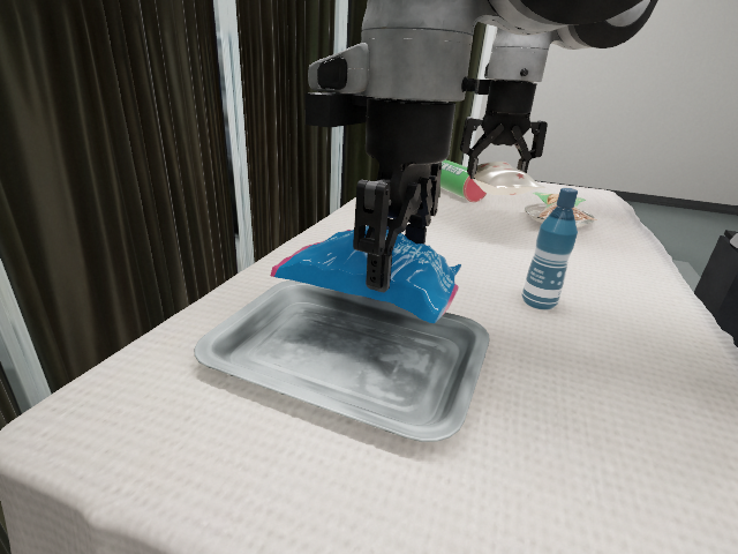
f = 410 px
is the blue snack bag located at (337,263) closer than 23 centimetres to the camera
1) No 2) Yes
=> 1)
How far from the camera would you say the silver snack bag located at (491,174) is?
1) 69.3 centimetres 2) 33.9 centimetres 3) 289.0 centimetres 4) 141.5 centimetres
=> 1)
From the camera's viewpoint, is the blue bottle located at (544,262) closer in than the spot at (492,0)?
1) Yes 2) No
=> 2)
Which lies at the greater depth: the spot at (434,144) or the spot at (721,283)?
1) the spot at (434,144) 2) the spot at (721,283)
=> 2)
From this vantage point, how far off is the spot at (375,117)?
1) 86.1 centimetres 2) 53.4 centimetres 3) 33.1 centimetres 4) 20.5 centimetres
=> 3)
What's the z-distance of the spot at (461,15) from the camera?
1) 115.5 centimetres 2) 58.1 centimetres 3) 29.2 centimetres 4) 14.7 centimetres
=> 3)
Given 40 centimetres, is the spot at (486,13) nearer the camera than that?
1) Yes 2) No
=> 1)
